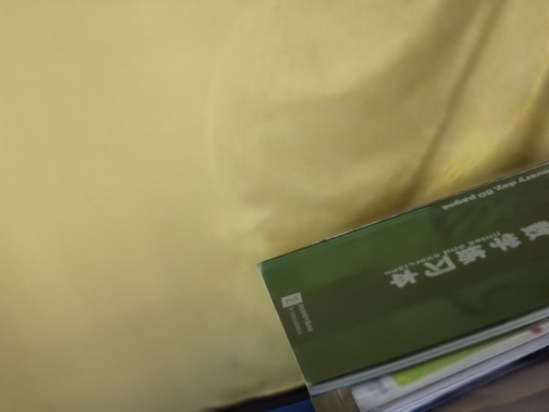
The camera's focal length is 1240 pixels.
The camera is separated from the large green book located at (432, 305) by 872 mm.
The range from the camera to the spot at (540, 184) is 985 mm.
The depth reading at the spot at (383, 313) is 881 mm.
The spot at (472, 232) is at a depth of 948 mm.
